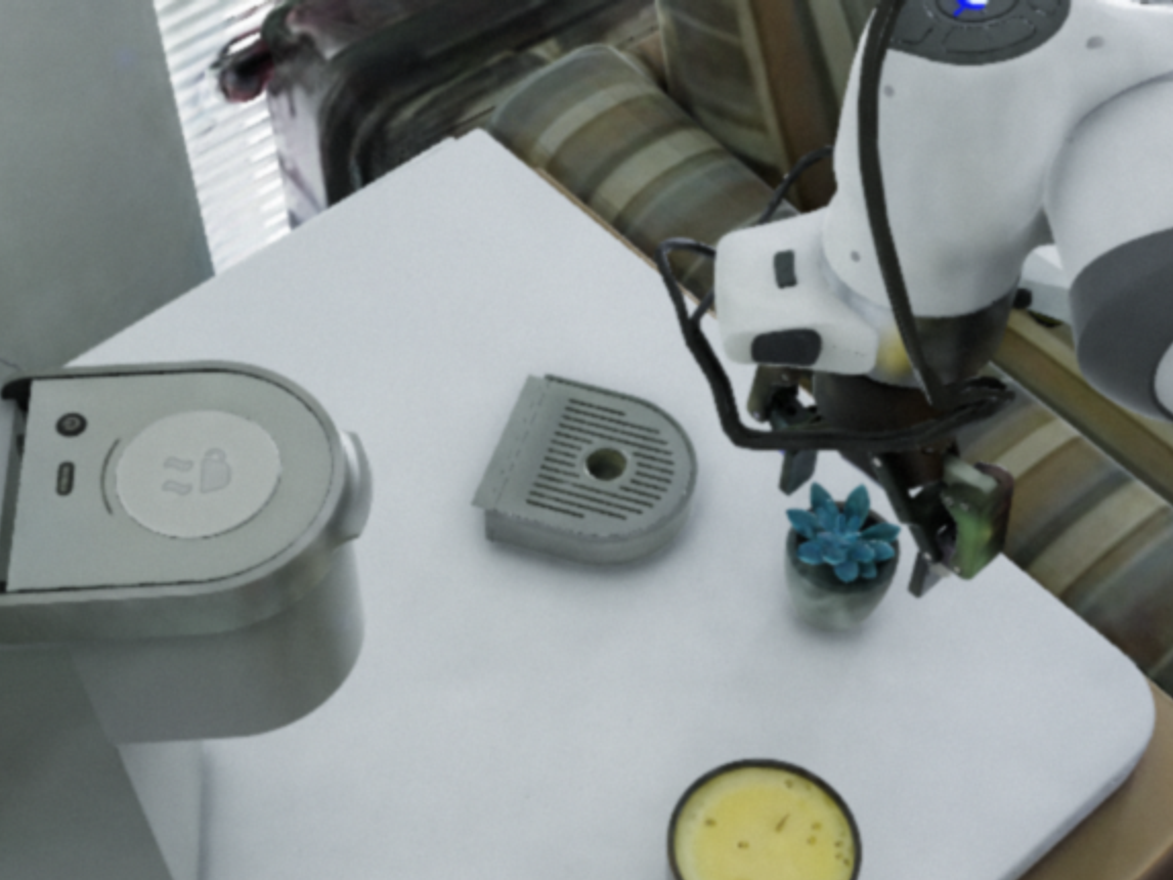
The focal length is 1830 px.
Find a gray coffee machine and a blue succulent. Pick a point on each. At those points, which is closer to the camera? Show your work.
Gray coffee machine: at (13, 715), depth ≈ 72.9 cm
Blue succulent: at (821, 559), depth ≈ 96.9 cm
Compare the depths: 72.9 < 96.9
Closer: gray coffee machine
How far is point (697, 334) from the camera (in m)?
0.836
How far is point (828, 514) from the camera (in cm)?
97.2
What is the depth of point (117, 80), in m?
1.518
